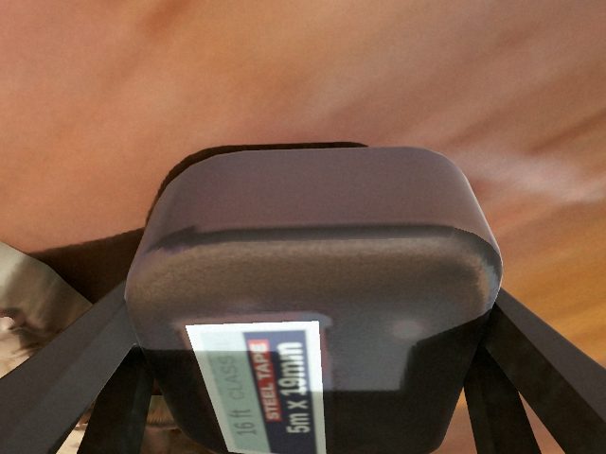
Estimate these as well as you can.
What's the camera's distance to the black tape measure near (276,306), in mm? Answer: The depth is 77 millimeters.
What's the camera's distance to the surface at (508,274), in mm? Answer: The depth is 152 millimeters.
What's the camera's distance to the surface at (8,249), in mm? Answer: The depth is 142 millimeters.
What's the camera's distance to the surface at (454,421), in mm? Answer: The depth is 218 millimeters.
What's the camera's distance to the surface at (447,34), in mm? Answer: The depth is 102 millimeters.
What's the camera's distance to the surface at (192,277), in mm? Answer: The depth is 73 millimeters.
